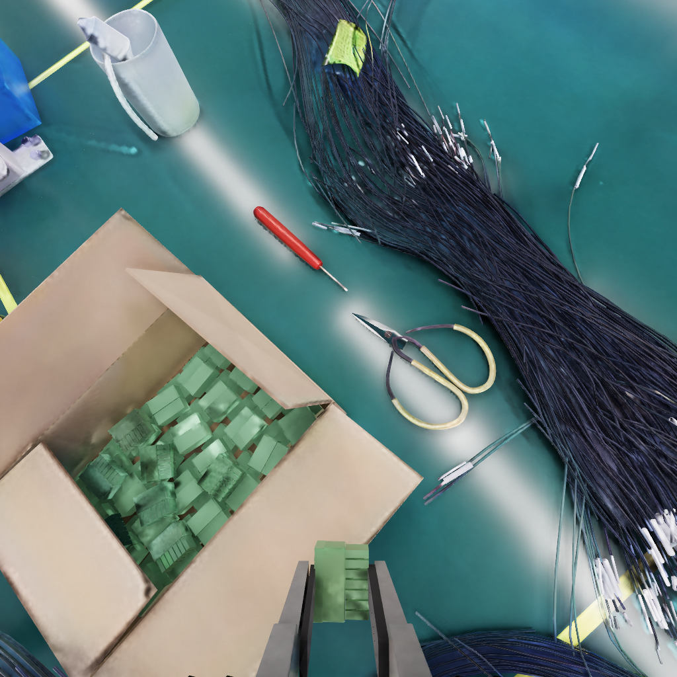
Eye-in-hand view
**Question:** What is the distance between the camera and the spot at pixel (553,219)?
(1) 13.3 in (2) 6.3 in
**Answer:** (1)

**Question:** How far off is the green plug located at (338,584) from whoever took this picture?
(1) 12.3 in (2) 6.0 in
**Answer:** (2)

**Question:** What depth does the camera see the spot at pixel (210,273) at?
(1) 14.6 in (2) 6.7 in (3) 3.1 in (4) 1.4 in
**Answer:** (1)

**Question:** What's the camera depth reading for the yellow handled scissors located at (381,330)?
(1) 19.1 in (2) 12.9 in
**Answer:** (2)

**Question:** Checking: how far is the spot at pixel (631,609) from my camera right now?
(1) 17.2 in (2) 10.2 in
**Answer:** (2)

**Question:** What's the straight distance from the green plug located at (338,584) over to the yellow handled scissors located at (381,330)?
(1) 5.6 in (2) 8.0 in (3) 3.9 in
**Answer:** (2)

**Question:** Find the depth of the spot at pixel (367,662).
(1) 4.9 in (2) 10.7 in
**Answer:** (2)

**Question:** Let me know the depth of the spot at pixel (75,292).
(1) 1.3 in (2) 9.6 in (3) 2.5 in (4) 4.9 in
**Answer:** (2)

